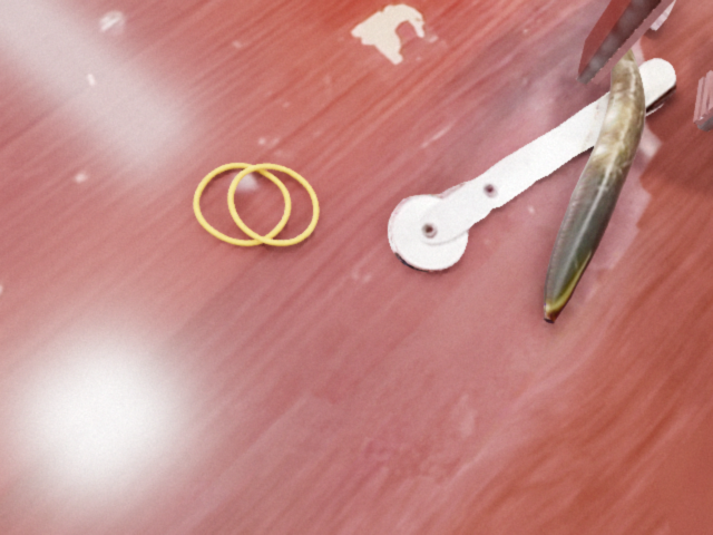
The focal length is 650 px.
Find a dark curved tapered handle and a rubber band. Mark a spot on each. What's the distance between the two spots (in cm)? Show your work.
Dark curved tapered handle: pixel (598, 192), depth: about 24.7 cm
Rubber band: pixel (247, 230), depth: about 22.8 cm
Offset in the image plane: about 13.1 cm
Depth offset = 24.7 - 22.8 = 1.9 cm
Straight-line distance = sqrt(offset in the image plane^2 + depth offset^2) = sqrt(13.1^2 + 1.9^2) = 13.2 cm
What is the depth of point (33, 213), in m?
0.224
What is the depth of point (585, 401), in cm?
23.7
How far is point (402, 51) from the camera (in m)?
0.271
